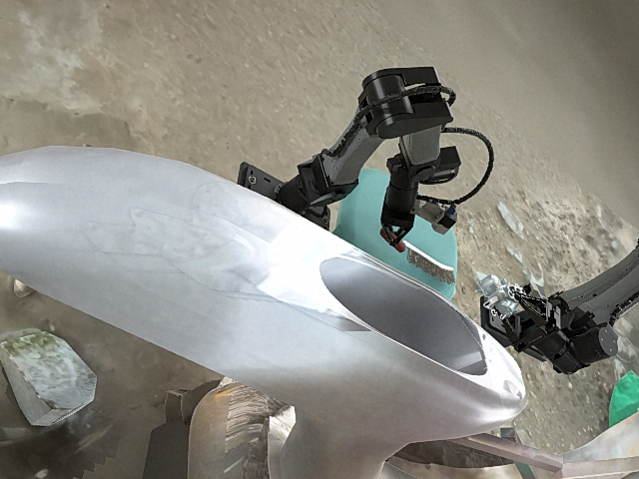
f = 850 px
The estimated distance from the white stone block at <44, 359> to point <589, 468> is ninety-six centimetres.
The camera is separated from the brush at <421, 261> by one hundred seventy-eight centimetres.
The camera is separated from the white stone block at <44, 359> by one hundred fifty-six centimetres.
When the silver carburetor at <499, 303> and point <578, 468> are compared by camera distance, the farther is the silver carburetor at <499, 303>.
